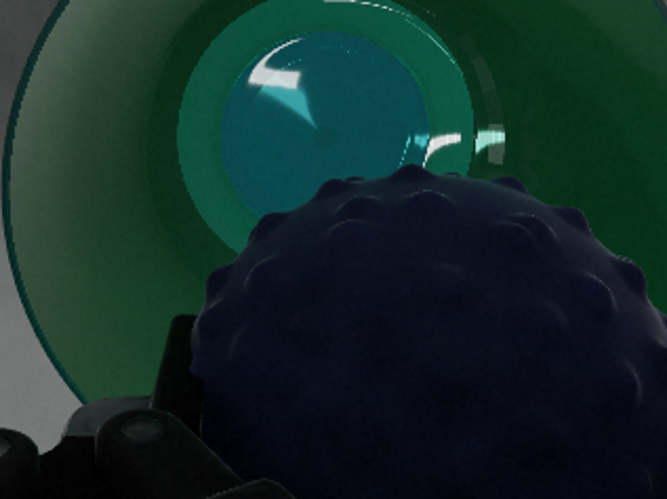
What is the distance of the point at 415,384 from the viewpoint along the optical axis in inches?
4.50

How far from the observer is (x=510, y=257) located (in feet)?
0.408

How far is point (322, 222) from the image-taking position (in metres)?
0.134

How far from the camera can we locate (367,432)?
0.371 ft

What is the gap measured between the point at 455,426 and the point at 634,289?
39 millimetres

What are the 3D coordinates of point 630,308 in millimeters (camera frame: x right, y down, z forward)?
(41, 8, 130)

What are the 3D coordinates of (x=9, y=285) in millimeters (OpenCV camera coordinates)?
(-103, 12, 277)

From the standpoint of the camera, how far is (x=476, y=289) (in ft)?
0.393

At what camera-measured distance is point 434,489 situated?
0.368 feet

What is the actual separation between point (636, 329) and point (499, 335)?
23 mm

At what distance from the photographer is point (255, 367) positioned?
12.3 cm

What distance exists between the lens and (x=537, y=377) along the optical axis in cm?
11.6

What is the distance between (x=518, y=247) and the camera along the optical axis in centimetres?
12.5

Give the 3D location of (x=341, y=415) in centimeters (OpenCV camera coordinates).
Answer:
(0.1, 2.1, 11.4)
